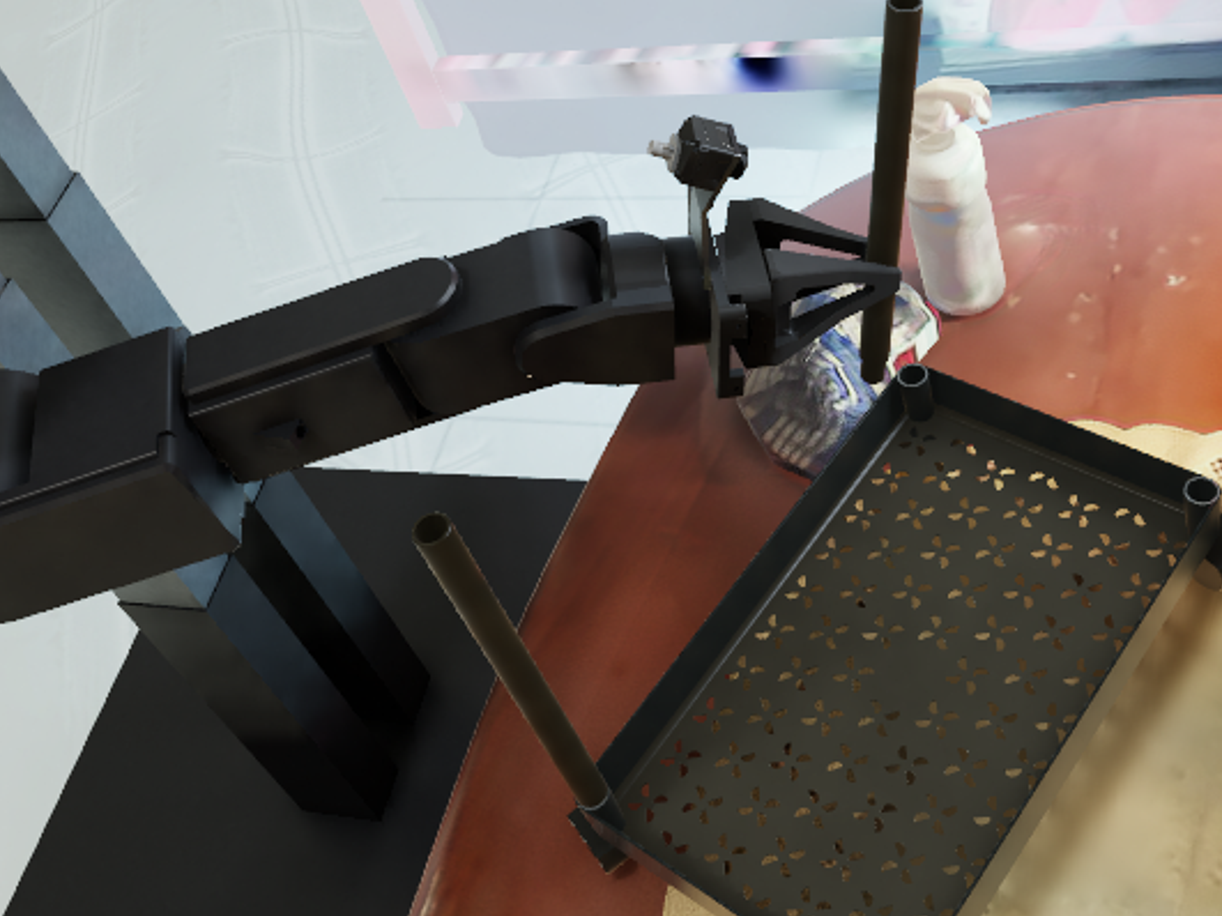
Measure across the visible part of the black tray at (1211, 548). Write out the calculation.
True span ≈ 19.8 cm
Opposite edges: (752, 557), (1059, 789)
Span in the image = √((1059 - 752)² + (789 - 557)²) = 385 px
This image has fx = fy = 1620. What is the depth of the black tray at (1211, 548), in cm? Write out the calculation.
Distance from the camera = focal length · true span / span in the image = 1620 · 19.8 / 385 = 83.3 cm
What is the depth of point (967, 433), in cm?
92.5
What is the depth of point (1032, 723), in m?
0.799
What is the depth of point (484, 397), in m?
0.837
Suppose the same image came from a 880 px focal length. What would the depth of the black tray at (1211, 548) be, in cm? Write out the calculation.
Distance from the camera = focal length · true span / span in the image = 880 · 19.8 / 385 = 45.3 cm
